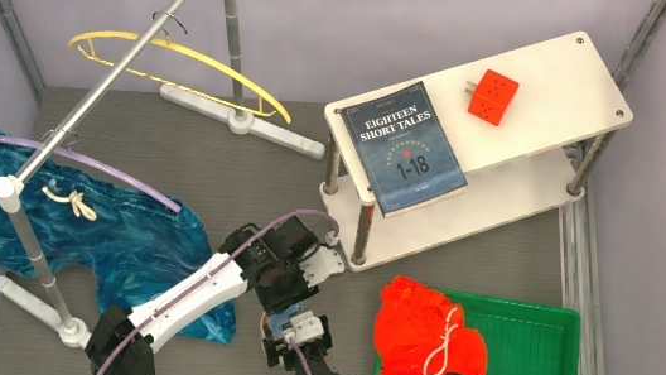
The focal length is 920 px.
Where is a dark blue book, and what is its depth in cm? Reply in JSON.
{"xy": [400, 176], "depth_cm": 150.8}
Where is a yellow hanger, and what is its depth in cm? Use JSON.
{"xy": [231, 72], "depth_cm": 148.0}
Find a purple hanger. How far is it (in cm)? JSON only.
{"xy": [88, 160], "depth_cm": 139.0}
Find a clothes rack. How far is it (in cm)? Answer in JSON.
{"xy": [70, 328], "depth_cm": 173.3}
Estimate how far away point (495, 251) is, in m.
1.86
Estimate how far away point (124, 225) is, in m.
1.55
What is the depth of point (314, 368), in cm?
145.6
